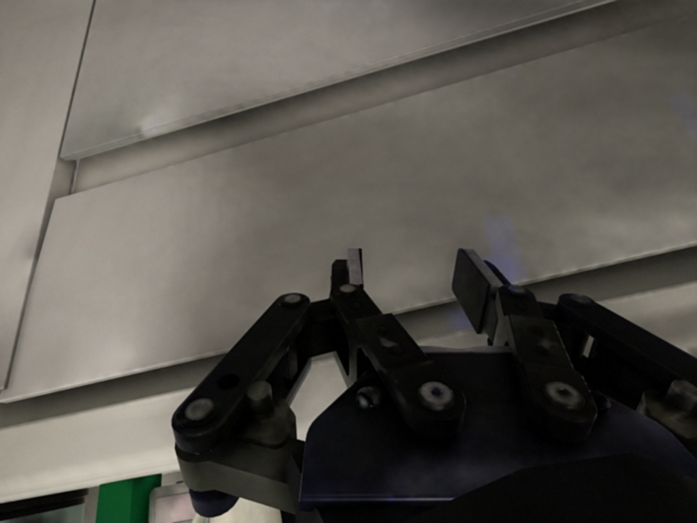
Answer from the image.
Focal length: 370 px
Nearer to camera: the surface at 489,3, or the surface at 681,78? the surface at 681,78
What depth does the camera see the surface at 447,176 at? 9.8 inches
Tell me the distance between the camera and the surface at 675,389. 3.4 inches
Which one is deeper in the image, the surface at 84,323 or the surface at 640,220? the surface at 84,323
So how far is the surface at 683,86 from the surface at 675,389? 10.0 inches
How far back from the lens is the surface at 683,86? 9.5 inches
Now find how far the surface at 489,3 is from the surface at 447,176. 6.8 inches
